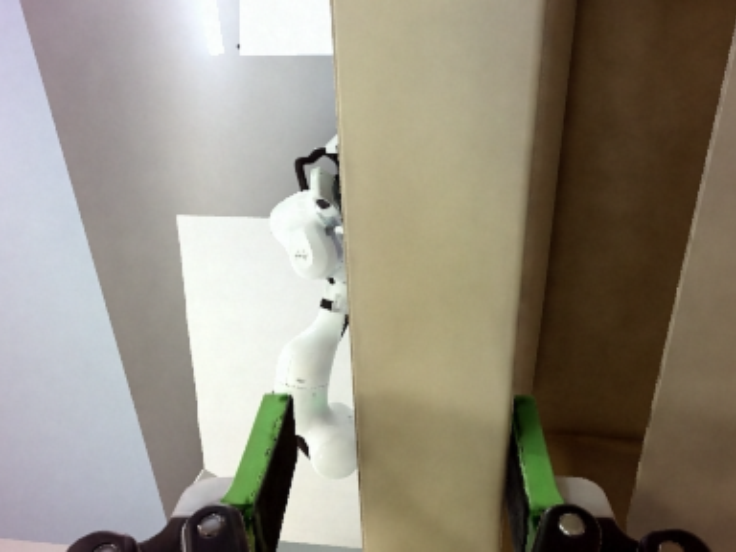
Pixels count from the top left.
point x=288, y=382 or point x=598, y=388 farther away: Point x=288, y=382.
point x=460, y=73 distance from lens: 10.3 cm.
3D dist point x=386, y=167 to point x=583, y=288: 25.3 cm.
